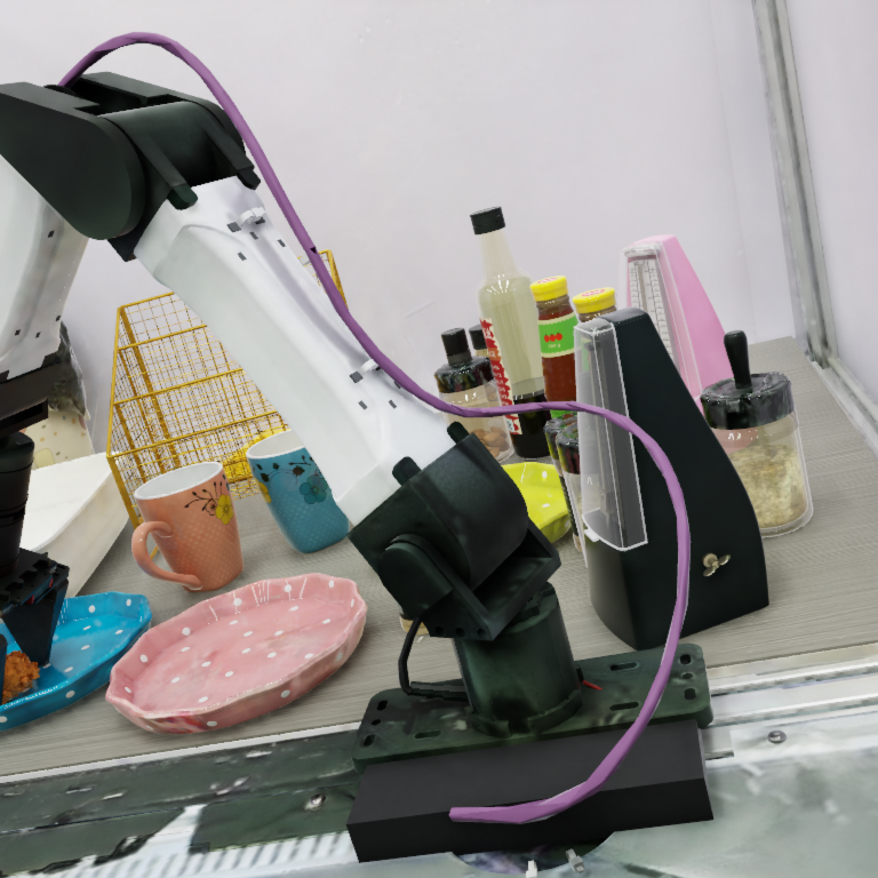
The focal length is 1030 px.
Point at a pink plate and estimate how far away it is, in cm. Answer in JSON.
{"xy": [198, 689], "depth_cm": 74.2}
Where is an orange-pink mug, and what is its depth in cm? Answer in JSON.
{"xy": [201, 516], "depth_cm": 91.2}
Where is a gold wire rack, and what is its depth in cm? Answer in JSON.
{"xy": [122, 421], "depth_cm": 109.4}
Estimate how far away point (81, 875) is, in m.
0.585
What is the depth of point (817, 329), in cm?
124.3
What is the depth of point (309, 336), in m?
0.544
